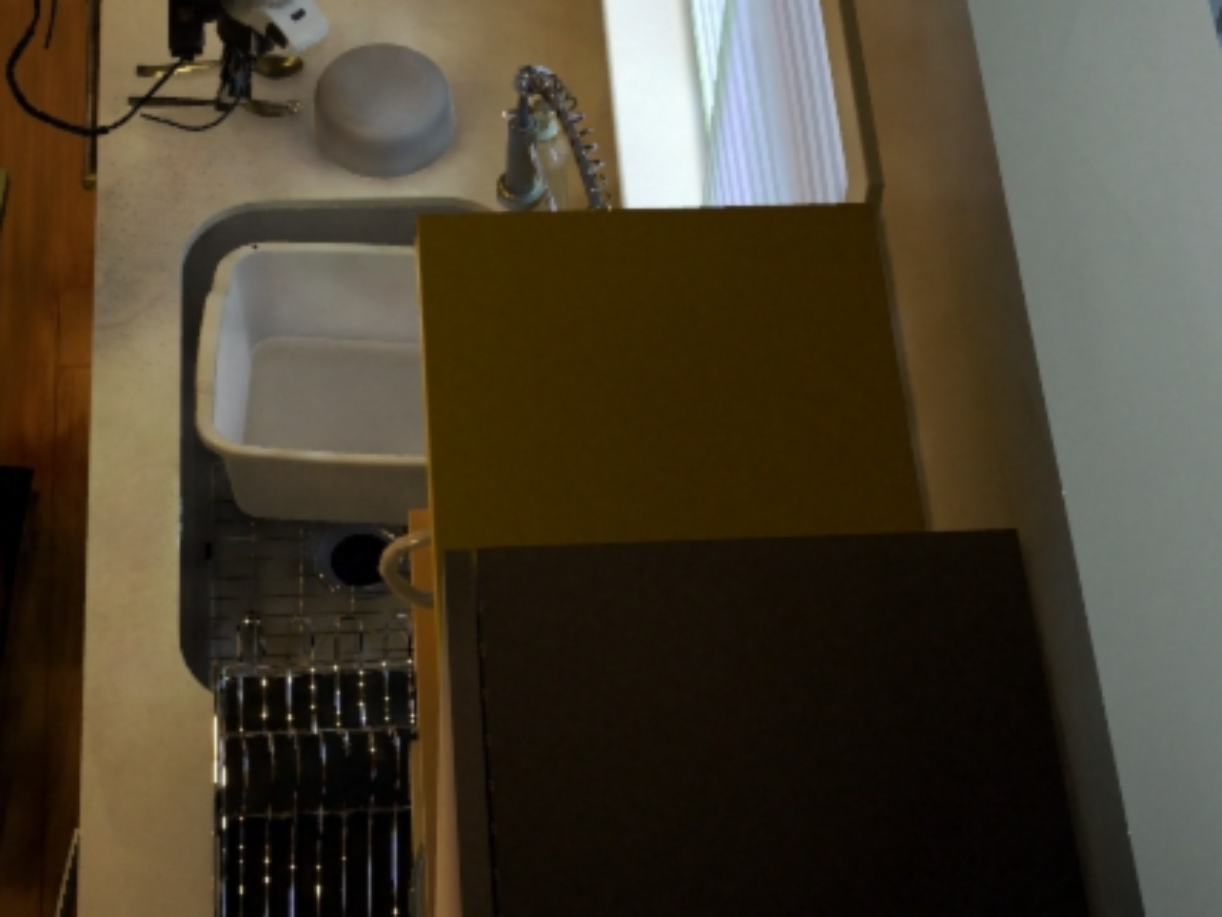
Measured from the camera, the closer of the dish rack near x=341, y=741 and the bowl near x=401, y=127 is the dish rack.
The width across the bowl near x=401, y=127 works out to 0.6 feet.
